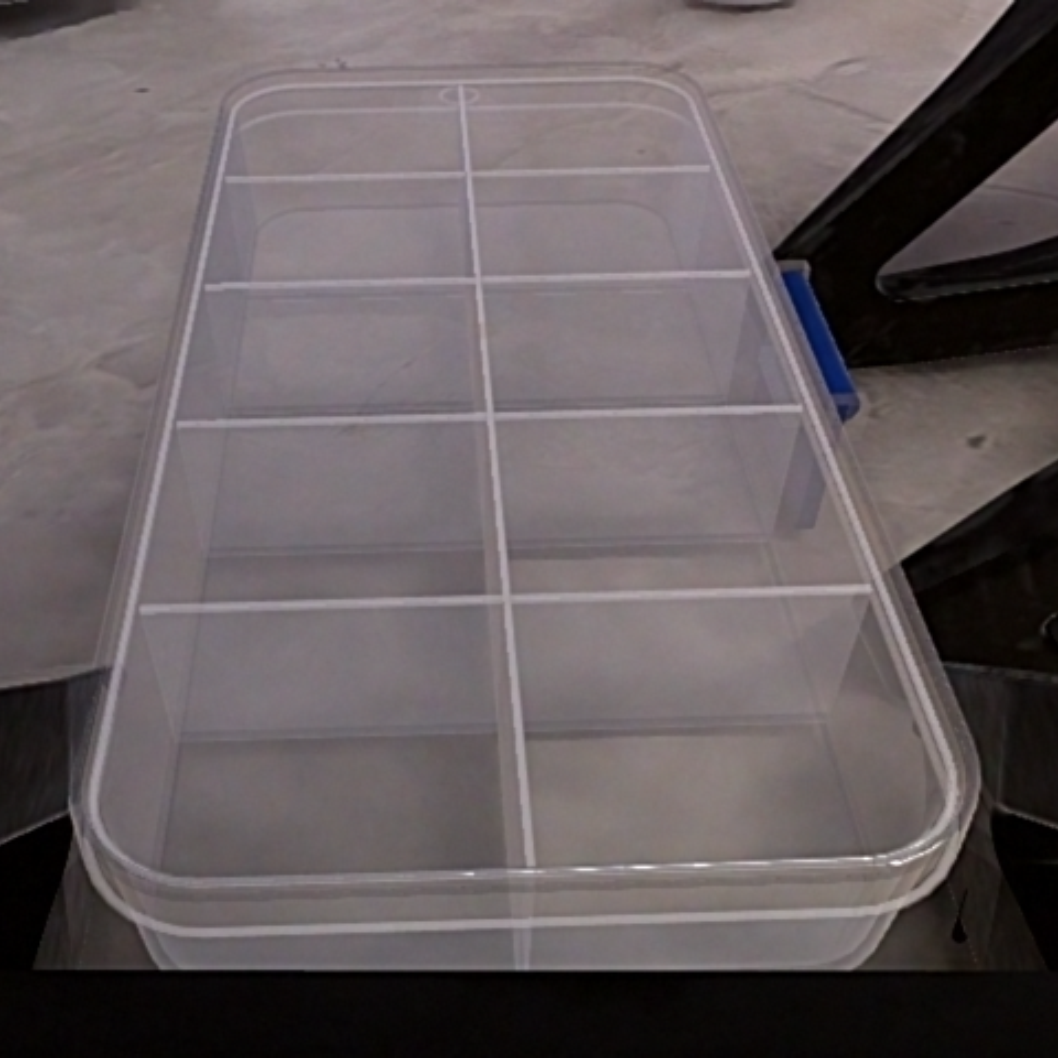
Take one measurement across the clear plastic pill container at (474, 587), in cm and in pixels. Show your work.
Actual size ≈ 6.5 cm
Opposite edges: (126, 515), (881, 515)
Size in pixels = 881 - 126 = 755 px
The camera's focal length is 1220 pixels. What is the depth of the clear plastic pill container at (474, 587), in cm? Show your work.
Depth = focal length * actual size / size in pixels = 1220 * 6.5 / 755 = 10.5 cm
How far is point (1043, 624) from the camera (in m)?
0.108
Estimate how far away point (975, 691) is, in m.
0.092
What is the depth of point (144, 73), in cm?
22.9
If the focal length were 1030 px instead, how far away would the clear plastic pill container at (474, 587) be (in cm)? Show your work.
Depth = focal length * actual size / size in pixels = 1030 * 6.5 / 755 = 8.9 cm
